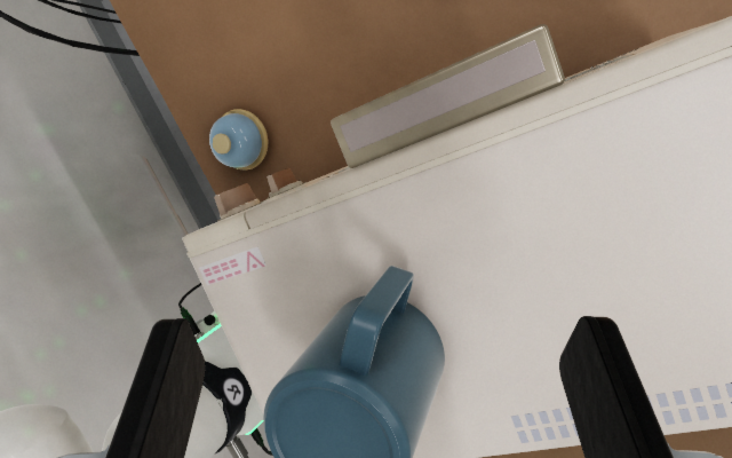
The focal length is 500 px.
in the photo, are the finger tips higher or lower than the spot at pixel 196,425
The finger tips are higher in the photo.

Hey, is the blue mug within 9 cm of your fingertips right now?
nope

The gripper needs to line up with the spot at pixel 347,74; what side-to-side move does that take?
Around 2.2 cm left.

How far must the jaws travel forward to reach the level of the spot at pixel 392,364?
About 5.9 cm along the axis.

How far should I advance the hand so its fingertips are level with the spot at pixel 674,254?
10.1 cm forward.

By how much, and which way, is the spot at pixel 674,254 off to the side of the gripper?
Roughly 15.7 cm right.

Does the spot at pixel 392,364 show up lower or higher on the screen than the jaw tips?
The spot at pixel 392,364 is lower in the image.

